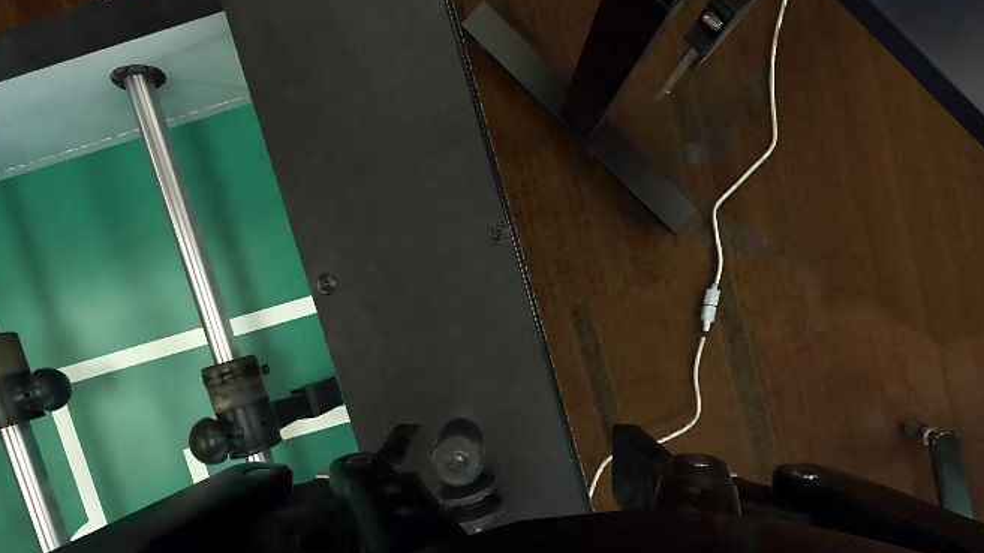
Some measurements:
Query: how do i move the hand so it points straight at the point at (459, 222), left/right and up/down
Result: Left: 2.3 centimeters / up: 8.8 centimeters
Query: Along the gripper's pointing direction, how far is the fingertip plane from the foosball rod at (238, 397)?
Result: About 15.6 centimeters
Query: Please estimate the fingertips' distance from the point at (321, 122).
Result: About 21.1 centimeters
Query: Would moving the gripper 20 centimeters in its pointing direction leave it still before the point at (459, 222)?
Result: No
Query: Relative to where the hand is now, is the foosball rod at (238, 397) left or right?
Result: Left
